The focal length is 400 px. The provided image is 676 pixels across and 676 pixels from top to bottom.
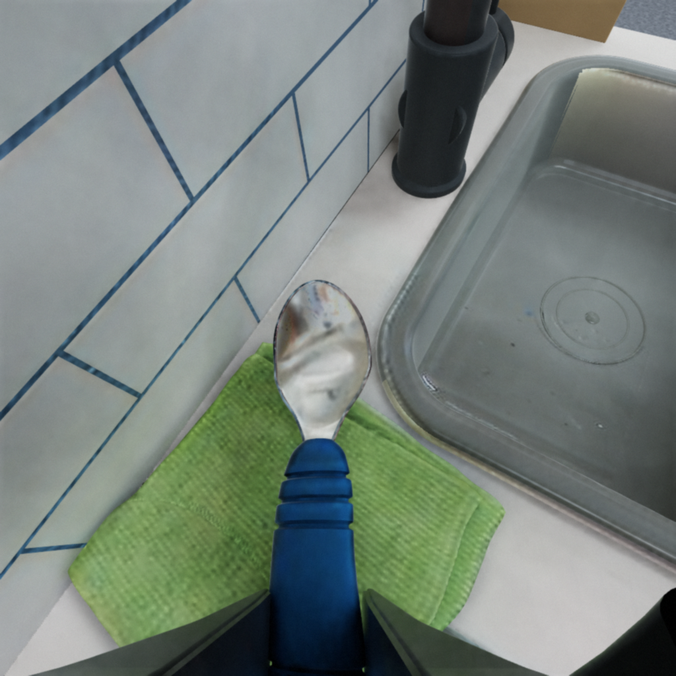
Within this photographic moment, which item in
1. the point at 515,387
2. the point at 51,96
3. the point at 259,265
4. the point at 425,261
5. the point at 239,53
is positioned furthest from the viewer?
the point at 515,387

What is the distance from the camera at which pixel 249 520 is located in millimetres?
133

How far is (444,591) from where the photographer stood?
122 mm

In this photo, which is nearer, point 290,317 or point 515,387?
point 290,317

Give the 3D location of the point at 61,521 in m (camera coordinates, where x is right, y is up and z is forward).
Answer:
(-0.082, -0.054, 0.119)

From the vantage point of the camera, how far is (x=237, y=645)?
65mm

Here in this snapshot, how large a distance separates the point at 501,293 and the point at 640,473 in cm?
11.5

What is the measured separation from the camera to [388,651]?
5.6 centimetres

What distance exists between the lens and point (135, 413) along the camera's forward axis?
127 millimetres

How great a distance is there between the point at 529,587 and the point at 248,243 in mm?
147

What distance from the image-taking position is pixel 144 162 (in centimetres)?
9.0

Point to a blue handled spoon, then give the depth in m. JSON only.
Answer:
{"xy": [319, 509], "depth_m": 0.095}

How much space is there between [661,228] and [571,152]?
7.5 cm

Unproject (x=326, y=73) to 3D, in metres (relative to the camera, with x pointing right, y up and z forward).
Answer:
(-0.004, 0.089, 0.136)

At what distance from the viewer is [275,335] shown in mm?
132

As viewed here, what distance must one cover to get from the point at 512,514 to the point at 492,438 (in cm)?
2.6

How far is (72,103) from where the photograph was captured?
0.072 m

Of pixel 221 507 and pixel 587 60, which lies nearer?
pixel 221 507
